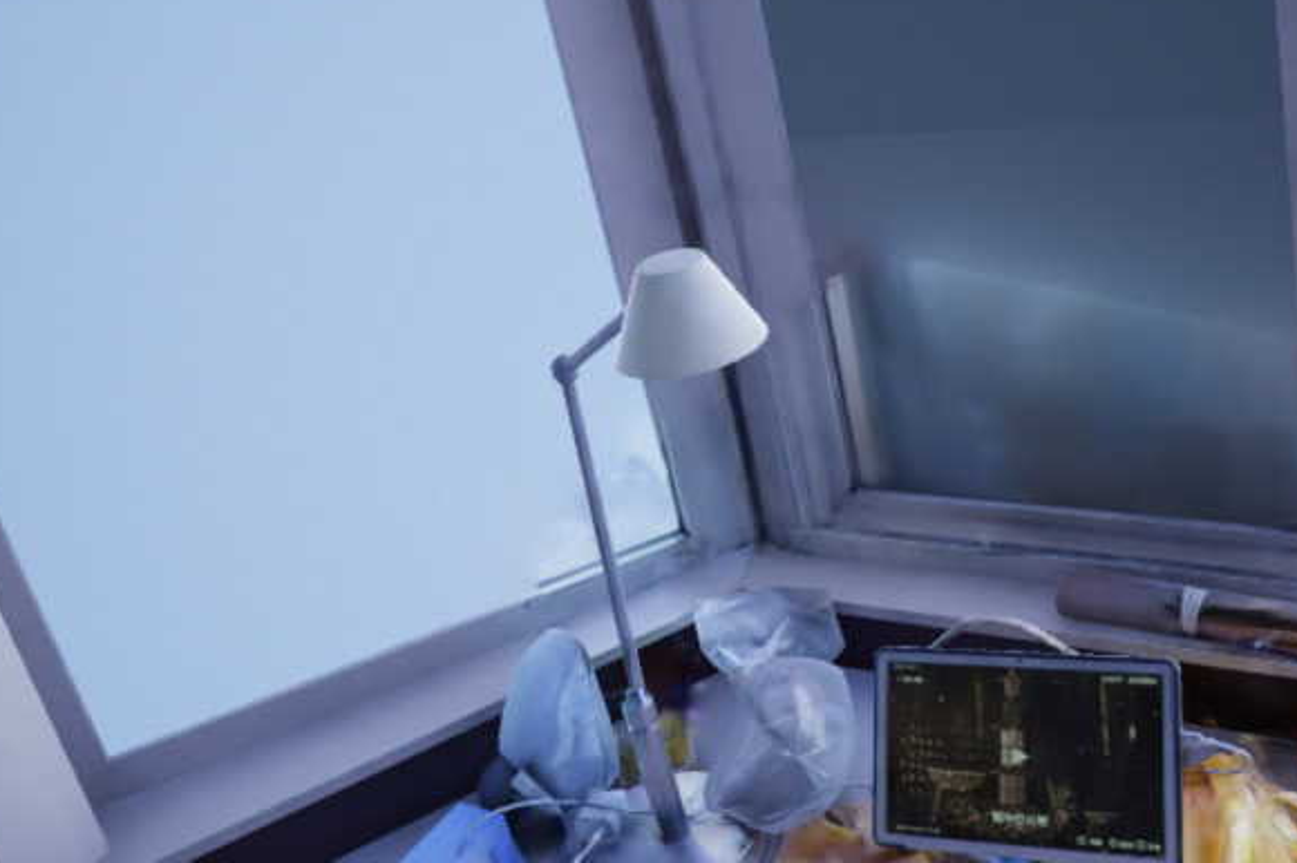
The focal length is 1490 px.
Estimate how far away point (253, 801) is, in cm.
149.5
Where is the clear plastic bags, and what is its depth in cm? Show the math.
Location: (777, 790)
Edges: (759, 829), (819, 659)
Size in the image = sqrt((819 - 759)^2 + (829 - 659)^2) = 180 px
Physical size ≈ 17.5 cm
Depth = focal length * physical size / size in the image = 1490 * 17.5 / 180 = 144.9 cm
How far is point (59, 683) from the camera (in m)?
1.50
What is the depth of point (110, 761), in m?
1.54
